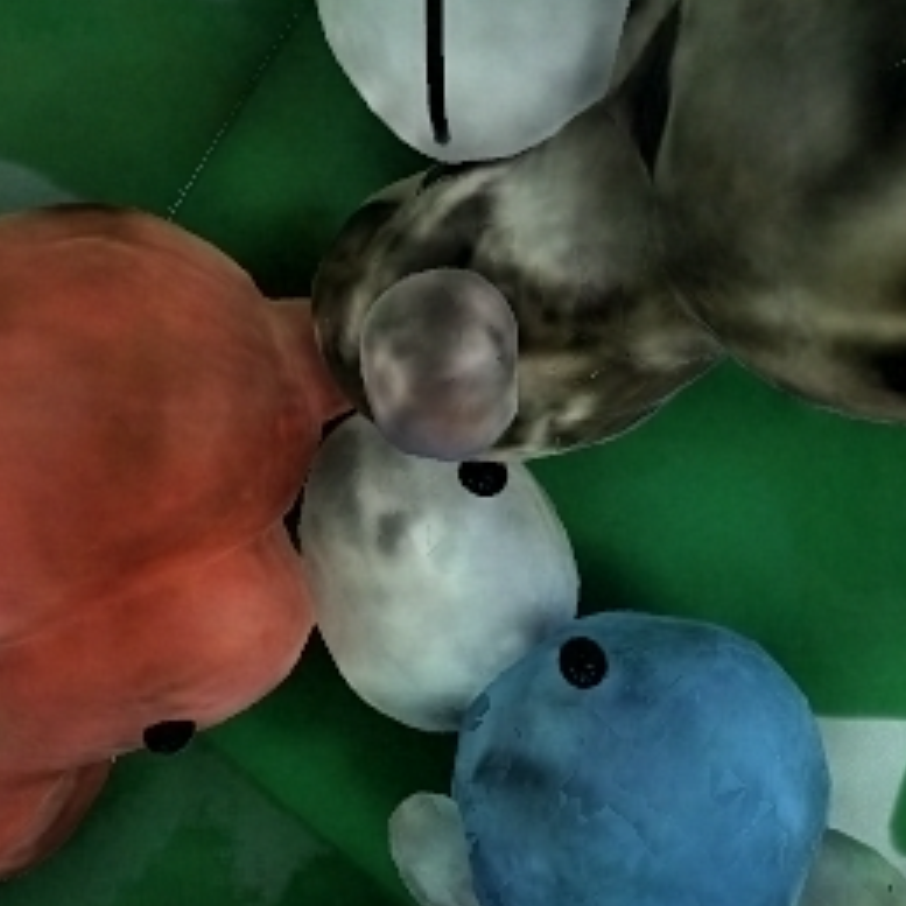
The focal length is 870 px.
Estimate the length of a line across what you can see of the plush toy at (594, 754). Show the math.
Actual size ≈ 3.1 cm
Endpoints: (416, 895), (745, 636)
Size in pixels = sqrt((745 - 416)^2 + (895 - 636)^2) = 419 px
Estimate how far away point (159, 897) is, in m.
0.10
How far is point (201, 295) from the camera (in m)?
0.07
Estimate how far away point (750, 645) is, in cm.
6.5
